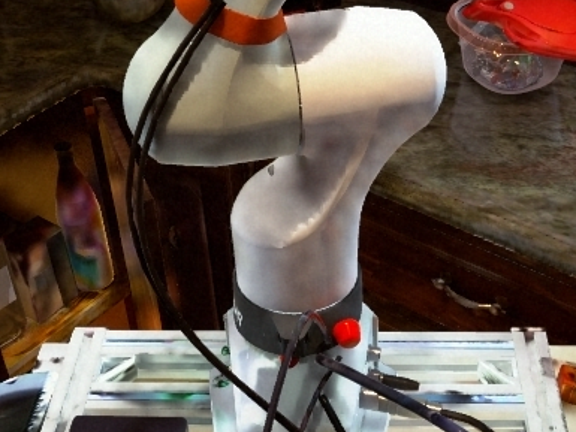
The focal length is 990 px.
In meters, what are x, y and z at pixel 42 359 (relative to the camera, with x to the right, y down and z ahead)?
(-0.271, 0.159, 1.103)

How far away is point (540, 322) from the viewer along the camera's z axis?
3.697 feet

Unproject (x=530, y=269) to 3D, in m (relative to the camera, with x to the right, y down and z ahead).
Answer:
(0.270, 0.060, 1.090)

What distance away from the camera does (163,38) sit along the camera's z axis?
73.6 cm

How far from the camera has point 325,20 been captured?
2.483ft

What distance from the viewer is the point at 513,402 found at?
961 mm

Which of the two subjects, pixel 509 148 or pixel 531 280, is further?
pixel 509 148

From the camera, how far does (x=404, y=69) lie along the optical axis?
29.46 inches

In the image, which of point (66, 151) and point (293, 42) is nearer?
point (293, 42)

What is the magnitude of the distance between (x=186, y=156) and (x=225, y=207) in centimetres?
66.6

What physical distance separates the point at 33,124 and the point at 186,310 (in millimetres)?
403

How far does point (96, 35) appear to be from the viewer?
1459mm

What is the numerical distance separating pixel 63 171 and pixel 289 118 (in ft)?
3.01

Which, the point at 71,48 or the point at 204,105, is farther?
the point at 71,48

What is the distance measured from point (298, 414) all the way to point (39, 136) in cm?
97.4

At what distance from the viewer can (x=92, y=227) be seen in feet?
5.38

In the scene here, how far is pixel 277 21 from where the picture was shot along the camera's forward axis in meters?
0.72
